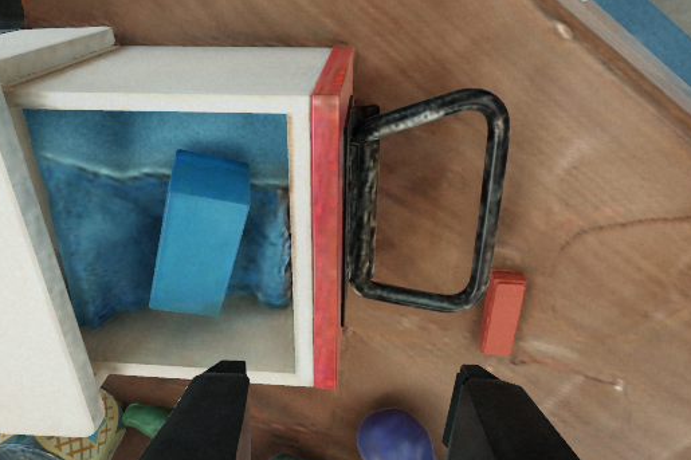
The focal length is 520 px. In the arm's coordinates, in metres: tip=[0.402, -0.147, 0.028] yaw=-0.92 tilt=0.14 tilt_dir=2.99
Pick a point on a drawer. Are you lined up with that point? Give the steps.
Drawer: pixel (320, 196)
Going straight down, the gripper lands at: (363, 204)
Gap right in the picture ≈ -0.013 m
Gap up in the picture ≈ 0.019 m
Picture right, in the arm's axes = (cos(yaw), sin(yaw)) = (cos(-0.92), sin(-0.92)) = (0.606, -0.796)
Picture up, in the arm's axes = (-sin(yaw), cos(yaw)) = (0.796, 0.606)
Move = gap right × picture right + gap up × picture up = -0.013 × (0.606, -0.796) + 0.019 × (0.796, 0.606) = (0.007, 0.022) m
Goal = tip + move = (0.402, -0.147) + (0.007, 0.022) = (0.409, -0.125) m
Length of the move = √(0.007² + 0.022²) = 0.023 m
Lined up (within 0.02 m)? 0.023 ≥ 0.02, so no
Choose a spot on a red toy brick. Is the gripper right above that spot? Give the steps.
Red toy brick: pixel (503, 282)
Going straight down, the gripper lands at: (363, 204)
Gap right in the picture ≈ 0.071 m
Gap up in the picture ≈ -0.058 m
Picture right, in the arm's axes = (cos(yaw), sin(yaw)) = (cos(-0.92), sin(-0.92)) = (0.606, -0.796)
Picture up, in the arm's axes = (-sin(yaw), cos(yaw)) = (0.796, 0.606)
Move = gap right × picture right + gap up × picture up = 0.071 × (0.606, -0.796) + (-0.058) × (0.796, 0.606) = (-0.003, -0.092) m
Goal = tip + move = (0.402, -0.147) + (-0.003, -0.092) = (0.399, -0.239) m
Length of the move = √((-0.003)² + (-0.092)²) = 0.092 m
Lined up (within 0.02 m)? 0.092 ≥ 0.02, so no
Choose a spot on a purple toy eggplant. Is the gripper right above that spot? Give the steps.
Purple toy eggplant: pixel (393, 447)
Going straight down, the gripper lands at: (363, 204)
Gap right in the picture ≈ 0.022 m
Gap up in the picture ≈ -0.153 m
Picture right, in the arm's axes = (cos(yaw), sin(yaw)) = (cos(-0.92), sin(-0.92)) = (0.606, -0.796)
Picture up, in the arm's axes = (-sin(yaw), cos(yaw)) = (0.796, 0.606)
Move = gap right × picture right + gap up × picture up = 0.022 × (0.606, -0.796) + (-0.153) × (0.796, 0.606) = (-0.108, -0.110) m
Goal = tip + move = (0.402, -0.147) + (-0.108, -0.110) = (0.294, -0.257) m
Length of the move = √((-0.108)² + (-0.110)²) = 0.154 m
Lined up (within 0.02 m)? 0.154 ≥ 0.02, so no
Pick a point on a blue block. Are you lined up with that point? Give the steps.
Blue block: pixel (219, 201)
Going straight down, the gripper lands at: (363, 204)
Gap right in the picture ≈ -0.049 m
Gap up in the picture ≈ 0.012 m
Picture right, in the arm's axes = (cos(yaw), sin(yaw)) = (cos(-0.92), sin(-0.92)) = (0.606, -0.796)
Picture up, in the arm's axes = (-sin(yaw), cos(yaw)) = (0.796, 0.606)
Move = gap right × picture right + gap up × picture up = -0.049 × (0.606, -0.796) + 0.012 × (0.796, 0.606) = (-0.020, 0.046) m
Goal = tip + move = (0.402, -0.147) + (-0.020, 0.046) = (0.382, -0.101) m
Length of the move = √((-0.020)² + 0.046²) = 0.050 m
Lined up (within 0.02 m)? 0.050 ≥ 0.02, so no
